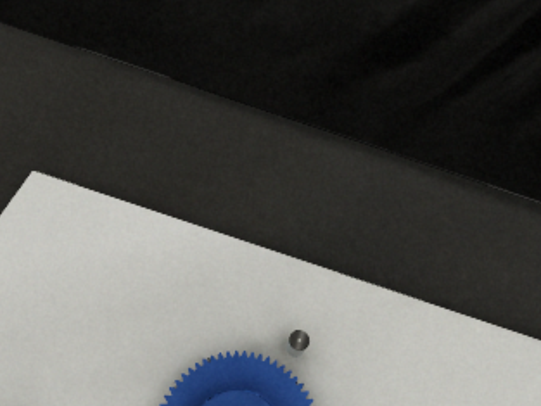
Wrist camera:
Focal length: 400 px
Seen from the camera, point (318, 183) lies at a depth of 21.1 centimeters.
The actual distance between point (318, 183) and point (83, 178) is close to 12.4 centimeters.
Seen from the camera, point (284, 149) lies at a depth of 22.1 centimeters.
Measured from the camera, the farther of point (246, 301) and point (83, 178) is point (83, 178).
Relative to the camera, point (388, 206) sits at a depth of 20.6 centimeters.
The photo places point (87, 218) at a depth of 19.1 centimeters.
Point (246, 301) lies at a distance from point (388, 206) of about 8.7 centimeters.
